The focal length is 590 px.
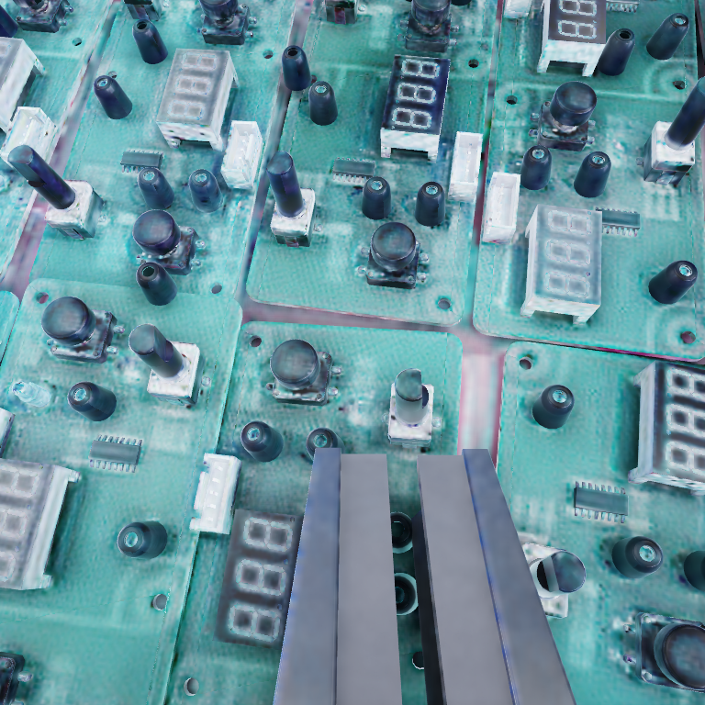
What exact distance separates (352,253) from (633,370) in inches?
2.64

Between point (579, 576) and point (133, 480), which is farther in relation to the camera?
point (133, 480)

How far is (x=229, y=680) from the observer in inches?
4.36

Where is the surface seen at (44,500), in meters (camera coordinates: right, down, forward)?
(-0.058, 0.028, 0.112)

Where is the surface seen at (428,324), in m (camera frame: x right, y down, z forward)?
(0.017, -0.006, 0.136)

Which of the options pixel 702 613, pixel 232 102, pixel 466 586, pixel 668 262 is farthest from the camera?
pixel 232 102

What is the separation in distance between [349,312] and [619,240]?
6.5 centimetres

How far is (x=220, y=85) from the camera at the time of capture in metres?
0.146

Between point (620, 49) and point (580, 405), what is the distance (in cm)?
9.0

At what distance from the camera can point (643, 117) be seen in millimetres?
149

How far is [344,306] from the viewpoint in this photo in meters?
0.136

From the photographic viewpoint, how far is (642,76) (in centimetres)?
15.3

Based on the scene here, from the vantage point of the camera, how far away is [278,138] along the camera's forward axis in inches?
6.18

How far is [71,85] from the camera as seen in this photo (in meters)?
0.160

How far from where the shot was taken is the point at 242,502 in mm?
122

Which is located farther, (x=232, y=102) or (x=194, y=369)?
(x=232, y=102)

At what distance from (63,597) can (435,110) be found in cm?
13.2
